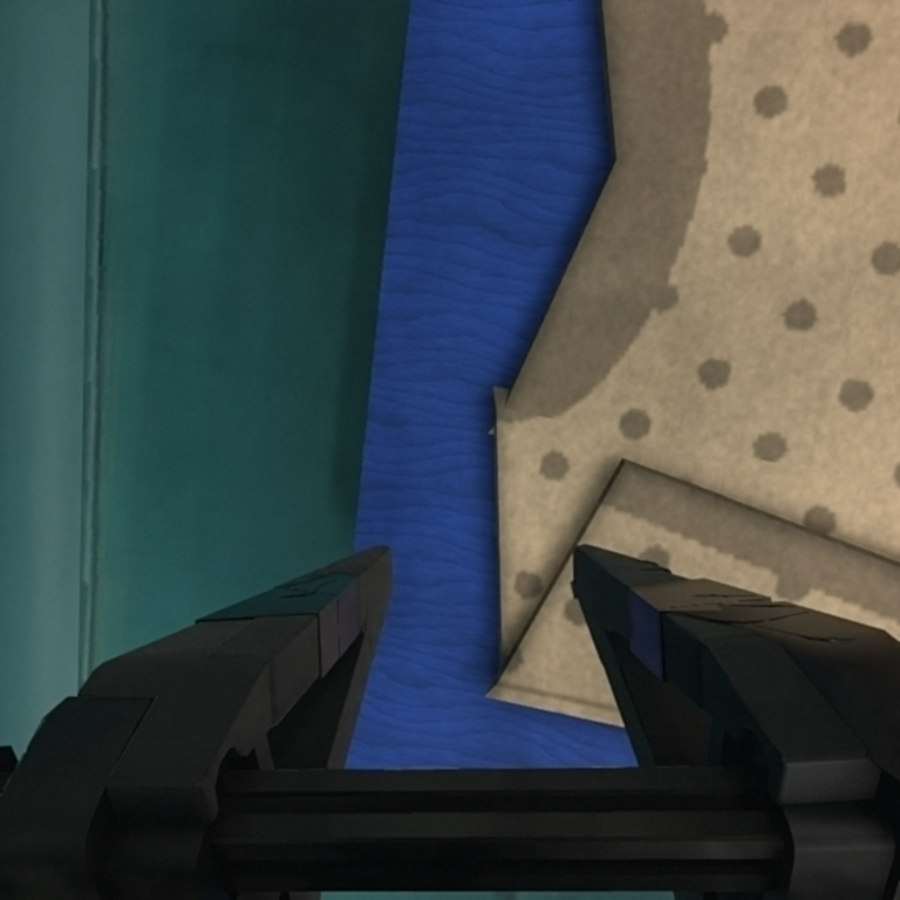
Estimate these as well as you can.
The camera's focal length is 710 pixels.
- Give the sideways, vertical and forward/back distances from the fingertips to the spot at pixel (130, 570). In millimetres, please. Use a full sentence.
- Your fingertips get to the spot at pixel (130, 570) if you move the hand 168 millimetres to the left, 108 millimetres down and 137 millimetres forward.
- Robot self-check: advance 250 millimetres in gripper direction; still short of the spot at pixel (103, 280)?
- no
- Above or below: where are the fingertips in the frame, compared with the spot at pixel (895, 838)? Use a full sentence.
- The fingertips appear above the spot at pixel (895, 838) in the frame.
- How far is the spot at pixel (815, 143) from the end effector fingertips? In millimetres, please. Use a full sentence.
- Right now, the spot at pixel (815, 143) is 139 millimetres from the gripper tips.
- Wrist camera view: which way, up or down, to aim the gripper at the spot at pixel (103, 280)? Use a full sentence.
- For the jaws to point directly at the spot at pixel (103, 280), the camera frame direction is up.
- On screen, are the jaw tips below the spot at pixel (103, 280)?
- Yes.
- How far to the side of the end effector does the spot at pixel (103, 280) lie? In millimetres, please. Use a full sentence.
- The horizontal offset in the image from the tool tip to the spot at pixel (103, 280) is 178 millimetres to the left.
